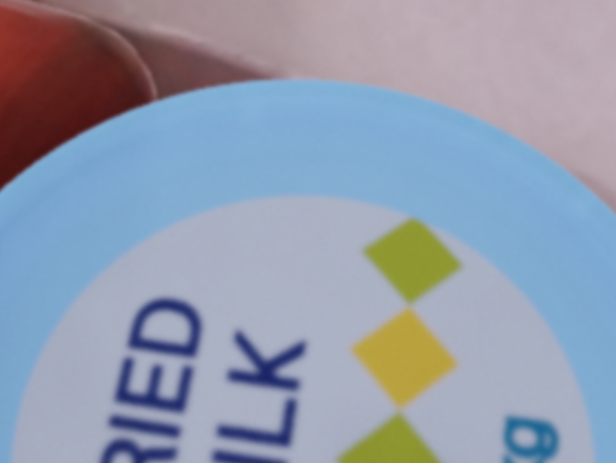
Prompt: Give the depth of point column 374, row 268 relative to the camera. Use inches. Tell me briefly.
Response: 3.6 inches from the camera.

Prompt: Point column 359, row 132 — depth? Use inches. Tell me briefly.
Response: Close to 4.1 inches.

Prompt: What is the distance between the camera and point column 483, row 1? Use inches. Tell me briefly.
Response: Depth: 6.9 inches.

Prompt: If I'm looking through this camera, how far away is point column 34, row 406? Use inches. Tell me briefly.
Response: Around 3.1 inches.

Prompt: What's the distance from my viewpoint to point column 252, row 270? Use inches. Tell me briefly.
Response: Roughly 3.6 inches.

